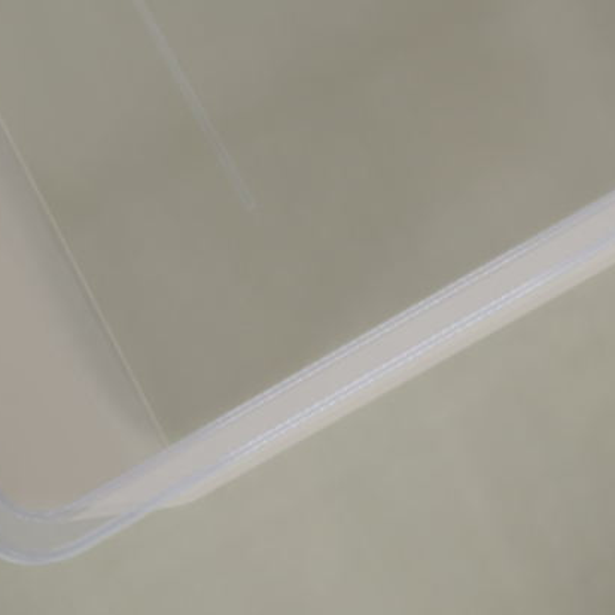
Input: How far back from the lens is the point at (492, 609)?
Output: 220 millimeters
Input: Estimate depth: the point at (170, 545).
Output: 229 millimeters
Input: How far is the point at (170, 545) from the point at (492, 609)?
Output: 56 millimeters
